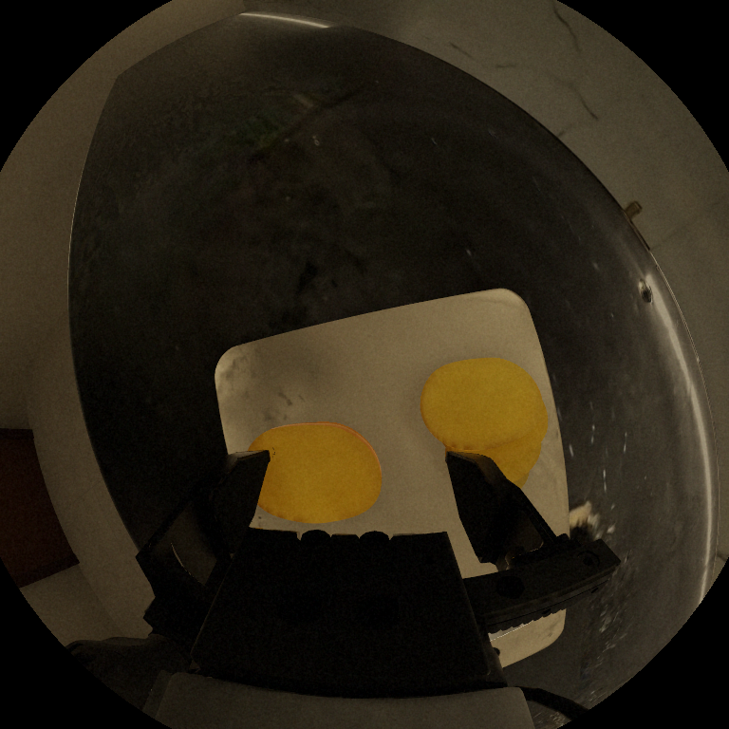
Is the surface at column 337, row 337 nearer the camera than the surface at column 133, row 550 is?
Yes
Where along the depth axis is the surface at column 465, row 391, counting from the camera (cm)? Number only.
14.5
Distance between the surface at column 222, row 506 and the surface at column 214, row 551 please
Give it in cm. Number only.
1.9
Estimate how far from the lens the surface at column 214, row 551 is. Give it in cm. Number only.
7.1
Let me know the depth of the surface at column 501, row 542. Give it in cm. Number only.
7.0
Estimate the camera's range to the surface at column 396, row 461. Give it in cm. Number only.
15.2
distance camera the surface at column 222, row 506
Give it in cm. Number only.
7.4
